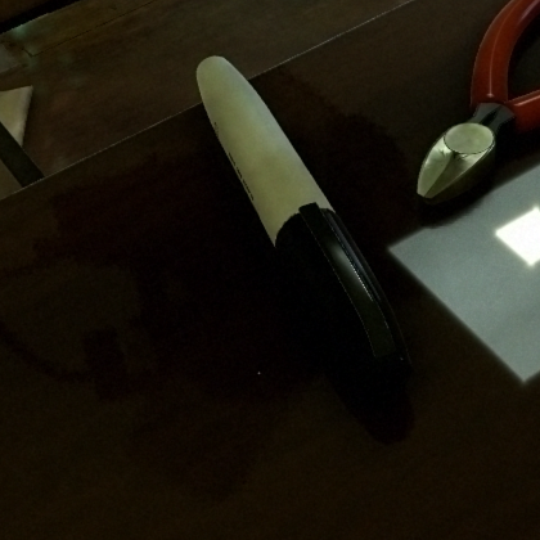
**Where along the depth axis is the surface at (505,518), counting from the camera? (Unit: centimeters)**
19.5

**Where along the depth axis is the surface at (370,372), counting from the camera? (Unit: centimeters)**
20.8

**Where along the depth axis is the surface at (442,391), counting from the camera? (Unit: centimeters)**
21.9

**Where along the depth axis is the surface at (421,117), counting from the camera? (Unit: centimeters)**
28.7

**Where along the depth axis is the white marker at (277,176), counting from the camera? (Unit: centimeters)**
25.0

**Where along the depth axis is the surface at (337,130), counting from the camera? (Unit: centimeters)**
28.9

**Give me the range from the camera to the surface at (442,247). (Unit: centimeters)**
25.0

